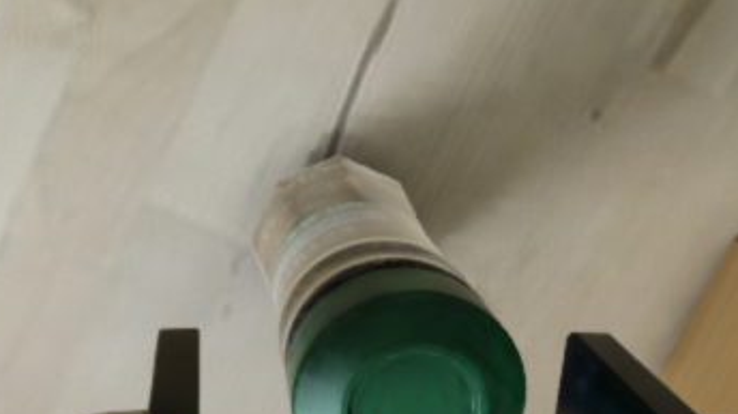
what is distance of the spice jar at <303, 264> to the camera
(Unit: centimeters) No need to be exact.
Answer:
Maybe 19 cm.
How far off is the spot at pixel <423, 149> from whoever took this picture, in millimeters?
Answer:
Looks like 270 mm.
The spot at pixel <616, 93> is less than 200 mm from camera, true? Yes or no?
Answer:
no
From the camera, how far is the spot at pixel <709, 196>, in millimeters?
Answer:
It's roughly 289 mm from the lens.
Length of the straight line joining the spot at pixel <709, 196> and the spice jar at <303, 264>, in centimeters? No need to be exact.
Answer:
I get 15 cm.
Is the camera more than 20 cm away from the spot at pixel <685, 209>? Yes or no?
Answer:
yes
